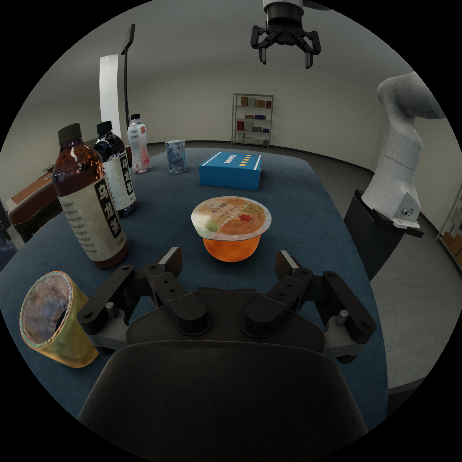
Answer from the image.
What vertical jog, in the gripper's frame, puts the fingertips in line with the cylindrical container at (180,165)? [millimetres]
130 mm up

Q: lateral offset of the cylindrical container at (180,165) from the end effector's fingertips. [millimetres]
148 mm to the left

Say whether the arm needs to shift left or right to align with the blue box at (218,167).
left

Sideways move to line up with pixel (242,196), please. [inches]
1.0 in to the right

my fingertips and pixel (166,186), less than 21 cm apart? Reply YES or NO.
NO

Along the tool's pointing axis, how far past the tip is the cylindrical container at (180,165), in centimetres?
approx. 34.3 cm

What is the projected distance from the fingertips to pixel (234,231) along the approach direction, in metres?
approx. 0.014 m

